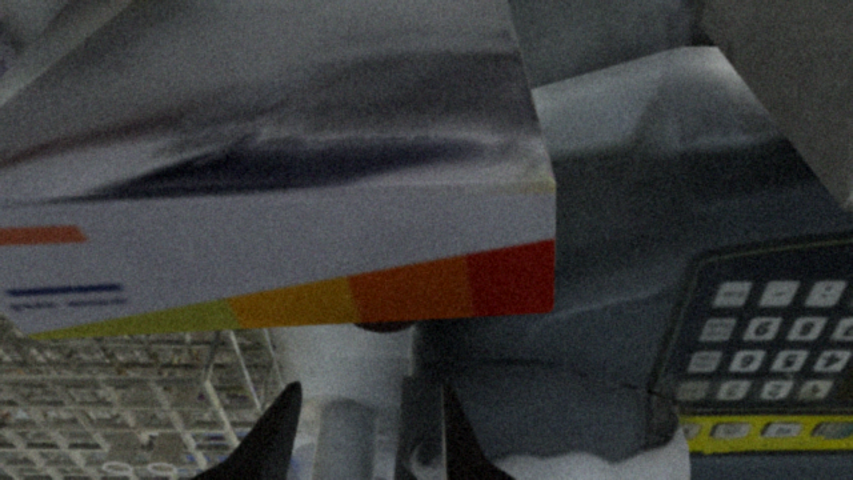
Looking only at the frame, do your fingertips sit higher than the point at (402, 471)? yes
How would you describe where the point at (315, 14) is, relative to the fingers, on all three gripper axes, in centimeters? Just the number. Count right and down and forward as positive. -1.5, -8.0, 4.8
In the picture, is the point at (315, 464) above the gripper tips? no
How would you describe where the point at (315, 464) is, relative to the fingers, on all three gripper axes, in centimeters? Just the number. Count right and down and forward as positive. -5.5, 18.6, 13.0
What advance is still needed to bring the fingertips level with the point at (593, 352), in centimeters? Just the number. 4.2
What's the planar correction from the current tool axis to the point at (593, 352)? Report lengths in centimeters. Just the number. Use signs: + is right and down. 6.9, 2.4
